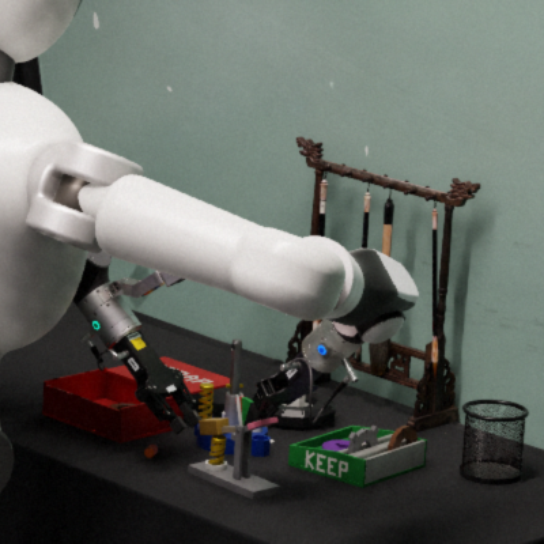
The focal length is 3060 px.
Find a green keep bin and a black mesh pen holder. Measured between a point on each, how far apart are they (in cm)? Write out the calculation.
Green keep bin: at (320, 463), depth ≈ 415.3 cm
Black mesh pen holder: at (505, 469), depth ≈ 420.7 cm
Gap across the image ≈ 25.6 cm
Depth gap = 420.7 - 415.3 = 5.4 cm
Distance = √(gap across the image² + depth gap²) = √(25.6² + 5.4²) = 26.2 cm
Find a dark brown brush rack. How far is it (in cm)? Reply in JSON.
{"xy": [426, 416], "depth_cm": 437.9}
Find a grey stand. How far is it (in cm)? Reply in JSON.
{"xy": [252, 484], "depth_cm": 406.6}
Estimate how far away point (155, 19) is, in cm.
478.8
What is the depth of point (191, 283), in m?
4.816
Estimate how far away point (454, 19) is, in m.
4.336
